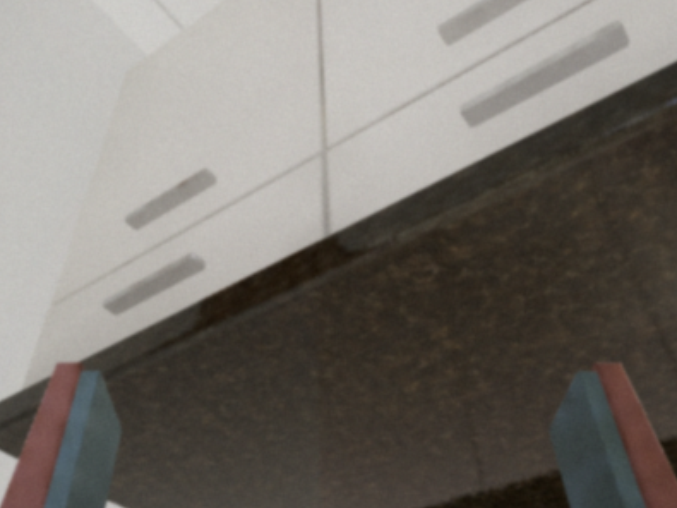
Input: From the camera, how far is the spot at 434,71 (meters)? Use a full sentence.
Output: The camera is separated from the spot at 434,71 by 0.695 m.
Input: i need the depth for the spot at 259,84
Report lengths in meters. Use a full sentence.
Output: Measured from the camera, the spot at 259,84 is 0.915 m away.
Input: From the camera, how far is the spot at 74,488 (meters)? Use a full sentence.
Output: Looking through the camera, the spot at 74,488 is about 0.099 m away.
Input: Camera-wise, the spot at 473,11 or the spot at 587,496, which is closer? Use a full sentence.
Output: Depth-wise, of the spot at 473,11 and the spot at 587,496, the nearer is the spot at 587,496.
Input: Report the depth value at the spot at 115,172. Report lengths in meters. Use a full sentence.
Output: Measured from the camera, the spot at 115,172 is 1.034 m away.
